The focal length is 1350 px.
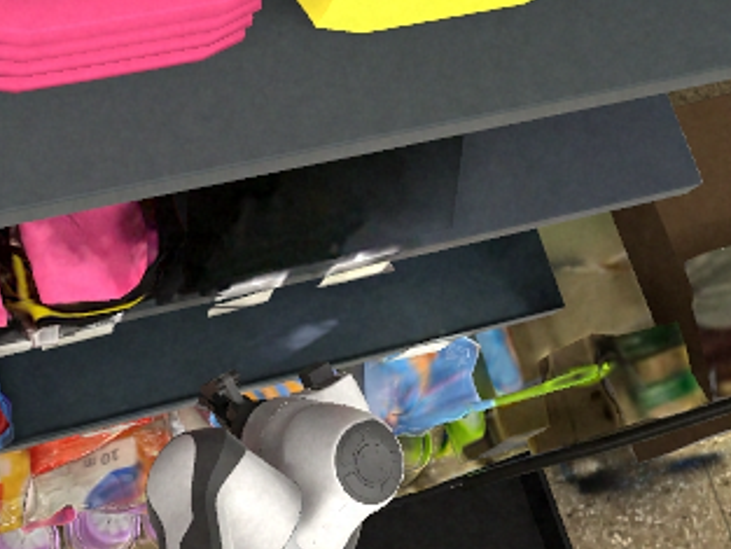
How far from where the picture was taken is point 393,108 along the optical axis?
1032 mm

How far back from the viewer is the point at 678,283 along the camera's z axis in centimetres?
221.5

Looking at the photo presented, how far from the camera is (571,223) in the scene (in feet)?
7.542

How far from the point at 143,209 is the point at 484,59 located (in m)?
0.383

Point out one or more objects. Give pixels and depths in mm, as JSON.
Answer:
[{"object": "green-handled brush", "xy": [547, 386], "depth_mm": 2046}]

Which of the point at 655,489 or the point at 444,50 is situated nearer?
the point at 444,50

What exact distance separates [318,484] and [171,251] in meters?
0.282

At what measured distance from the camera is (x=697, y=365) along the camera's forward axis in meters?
2.223

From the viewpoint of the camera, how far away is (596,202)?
1503mm

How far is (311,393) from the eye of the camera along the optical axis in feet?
4.154

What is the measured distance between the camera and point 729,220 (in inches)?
88.71

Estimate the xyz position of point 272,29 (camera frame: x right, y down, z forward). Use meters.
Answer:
(-0.070, -0.186, 1.018)

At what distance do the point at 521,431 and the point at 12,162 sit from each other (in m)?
1.385

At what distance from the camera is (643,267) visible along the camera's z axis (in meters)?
2.287

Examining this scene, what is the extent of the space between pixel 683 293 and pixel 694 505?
453mm

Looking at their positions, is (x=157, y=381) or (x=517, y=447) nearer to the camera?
(x=157, y=381)

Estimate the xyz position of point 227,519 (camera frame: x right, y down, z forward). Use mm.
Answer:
(-110, 196, 1078)

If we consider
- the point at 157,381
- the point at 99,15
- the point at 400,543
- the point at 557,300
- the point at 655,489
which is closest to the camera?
the point at 99,15
